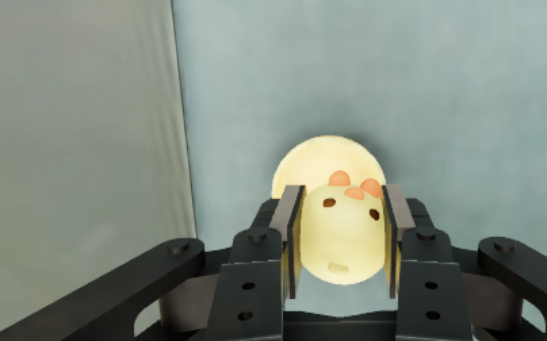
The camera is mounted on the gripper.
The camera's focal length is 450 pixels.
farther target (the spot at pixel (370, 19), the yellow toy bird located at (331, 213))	The spot at pixel (370, 19).
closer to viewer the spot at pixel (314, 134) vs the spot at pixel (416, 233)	The spot at pixel (416, 233).
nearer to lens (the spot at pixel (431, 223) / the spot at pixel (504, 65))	The spot at pixel (431, 223).
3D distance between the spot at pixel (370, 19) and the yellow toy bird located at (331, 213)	3.4 inches.
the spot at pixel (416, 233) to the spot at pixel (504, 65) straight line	4.2 inches.
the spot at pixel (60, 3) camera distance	7.5 inches.
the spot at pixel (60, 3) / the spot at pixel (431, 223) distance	6.4 inches.
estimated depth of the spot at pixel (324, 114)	7.5 inches.
